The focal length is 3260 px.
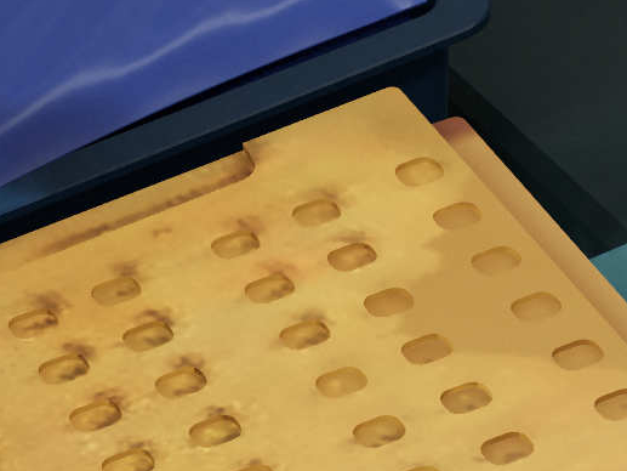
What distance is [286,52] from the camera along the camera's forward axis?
4.270 ft

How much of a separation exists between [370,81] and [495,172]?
27.1 centimetres

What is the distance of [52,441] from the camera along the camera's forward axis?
3.122ft

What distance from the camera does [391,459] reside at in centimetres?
93.7

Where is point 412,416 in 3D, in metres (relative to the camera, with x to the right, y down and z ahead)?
(0.029, 0.053, 0.951)

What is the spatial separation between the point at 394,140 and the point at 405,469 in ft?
0.516

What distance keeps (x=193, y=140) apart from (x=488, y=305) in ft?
0.979

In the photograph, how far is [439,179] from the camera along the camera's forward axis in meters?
1.039

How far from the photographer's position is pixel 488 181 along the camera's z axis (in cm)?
105.0

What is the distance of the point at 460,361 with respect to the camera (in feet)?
3.180

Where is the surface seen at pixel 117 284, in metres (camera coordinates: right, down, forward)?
(-0.061, 0.015, 1.010)

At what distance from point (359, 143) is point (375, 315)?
0.084 m

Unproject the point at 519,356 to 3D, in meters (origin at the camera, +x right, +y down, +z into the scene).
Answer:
(0.061, 0.036, 0.969)

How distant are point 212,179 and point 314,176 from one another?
0.110 feet

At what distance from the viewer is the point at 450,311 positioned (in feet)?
3.240

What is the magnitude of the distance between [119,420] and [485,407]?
10.7 cm

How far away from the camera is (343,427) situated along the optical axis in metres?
0.949

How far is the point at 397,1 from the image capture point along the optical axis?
132.3 centimetres
